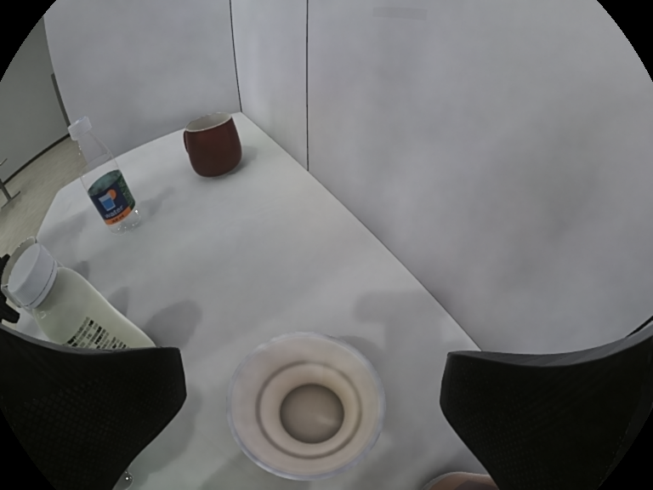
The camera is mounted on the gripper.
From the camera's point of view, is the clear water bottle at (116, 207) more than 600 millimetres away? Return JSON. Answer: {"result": false}
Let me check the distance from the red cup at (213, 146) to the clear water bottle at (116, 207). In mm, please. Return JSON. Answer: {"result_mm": 169}
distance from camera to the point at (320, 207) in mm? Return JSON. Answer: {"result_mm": 323}
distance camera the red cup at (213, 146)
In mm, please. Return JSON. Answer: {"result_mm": 331}
